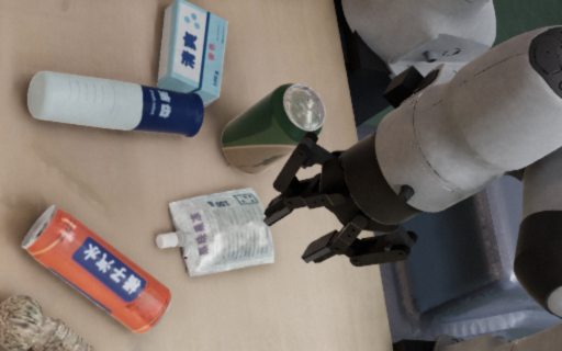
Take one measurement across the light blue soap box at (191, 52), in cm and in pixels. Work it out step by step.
Actual span ≈ 6.8 cm
Edges: (161, 49), (223, 57)
Apparent span = √((223 - 161)² + (57 - 49)²) = 63 px
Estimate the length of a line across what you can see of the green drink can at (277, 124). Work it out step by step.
Actual span ≈ 12.2 cm
Edges: (227, 160), (319, 96)
Apparent span = √((319 - 227)² + (160 - 96)²) = 112 px
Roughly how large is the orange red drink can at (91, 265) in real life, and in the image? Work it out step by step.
Actual span ≈ 15.0 cm
Edges: (35, 223), (162, 318)
Apparent span = √((162 - 35)² + (318 - 223)²) = 159 px
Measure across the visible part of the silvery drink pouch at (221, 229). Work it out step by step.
Actual span ≈ 8.3 cm
Edges: (215, 193), (229, 269)
Apparent span = √((229 - 215)² + (269 - 193)²) = 77 px
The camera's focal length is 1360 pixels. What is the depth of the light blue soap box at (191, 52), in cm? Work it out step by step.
Depth = focal length × actual span / apparent span = 1360 × 6.8 / 63 = 146.8 cm
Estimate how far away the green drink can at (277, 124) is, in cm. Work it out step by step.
Depth = focal length × actual span / apparent span = 1360 × 12.2 / 112 = 148.1 cm
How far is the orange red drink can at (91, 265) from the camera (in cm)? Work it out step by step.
Depth = focal length × actual span / apparent span = 1360 × 15.0 / 159 = 128.3 cm
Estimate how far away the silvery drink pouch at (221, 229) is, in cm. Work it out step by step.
Depth = focal length × actual span / apparent span = 1360 × 8.3 / 77 = 146.6 cm
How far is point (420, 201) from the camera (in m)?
1.044
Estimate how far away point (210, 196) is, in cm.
141.2
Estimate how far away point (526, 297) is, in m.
1.654
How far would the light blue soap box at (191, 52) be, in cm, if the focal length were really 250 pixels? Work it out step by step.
Depth = focal length × actual span / apparent span = 250 × 6.8 / 63 = 27.0 cm
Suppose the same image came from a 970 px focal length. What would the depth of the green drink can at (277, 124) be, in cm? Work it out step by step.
Depth = focal length × actual span / apparent span = 970 × 12.2 / 112 = 105.7 cm
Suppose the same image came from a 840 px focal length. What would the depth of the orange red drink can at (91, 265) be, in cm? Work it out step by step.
Depth = focal length × actual span / apparent span = 840 × 15.0 / 159 = 79.2 cm
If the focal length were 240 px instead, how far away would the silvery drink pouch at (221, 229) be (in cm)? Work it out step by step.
Depth = focal length × actual span / apparent span = 240 × 8.3 / 77 = 25.9 cm
